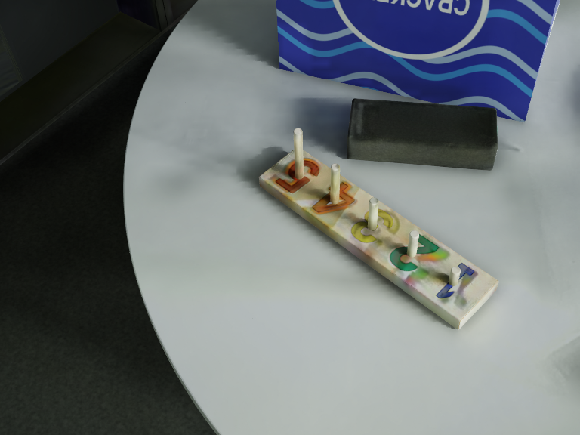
Looking through the camera, the spot at pixel (20,297) is about 1.92 meters away.
The estimated depth of the dark gray block at (433,135) from the camera is 0.69 meters.
The wooden peg number board at (410,260) has a depth from the camera of 0.63 meters.
Between the spot at pixel (157,171) and the spot at pixel (103,230), the more distant from the lens is the spot at pixel (103,230).
